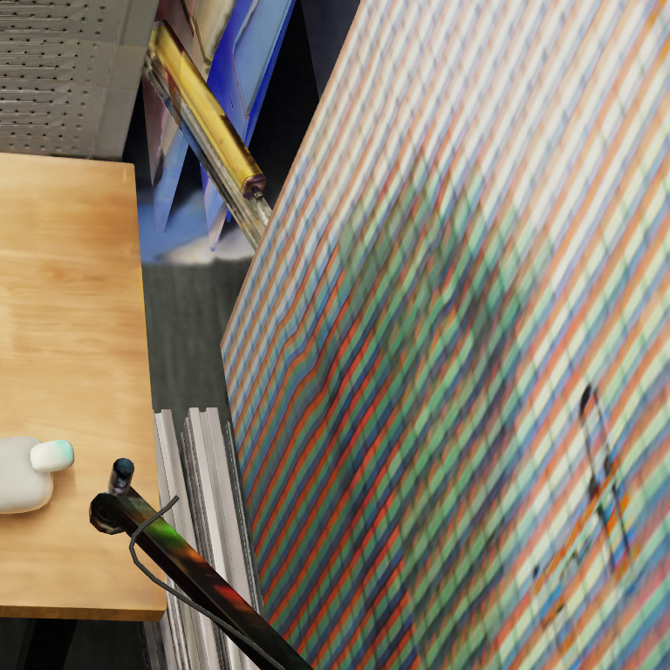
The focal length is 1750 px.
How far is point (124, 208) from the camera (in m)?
2.043
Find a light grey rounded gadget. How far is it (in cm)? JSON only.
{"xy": [30, 464], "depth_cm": 171.6}
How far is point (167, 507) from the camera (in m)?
1.360
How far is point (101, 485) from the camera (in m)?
1.803
